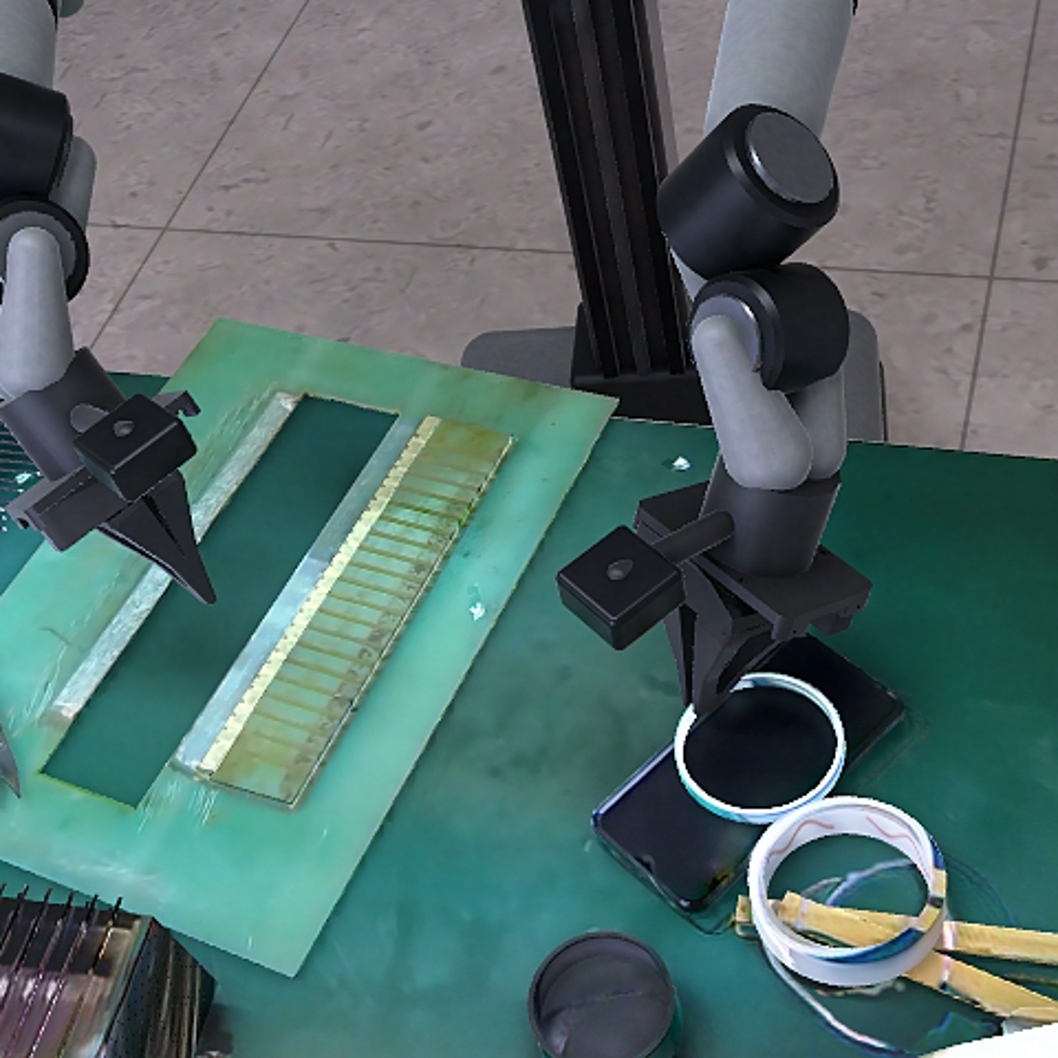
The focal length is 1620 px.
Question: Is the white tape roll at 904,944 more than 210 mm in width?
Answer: no

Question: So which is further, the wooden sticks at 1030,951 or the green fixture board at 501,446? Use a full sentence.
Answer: Of the wooden sticks at 1030,951 and the green fixture board at 501,446, the more distant from the viewpoint is the green fixture board.

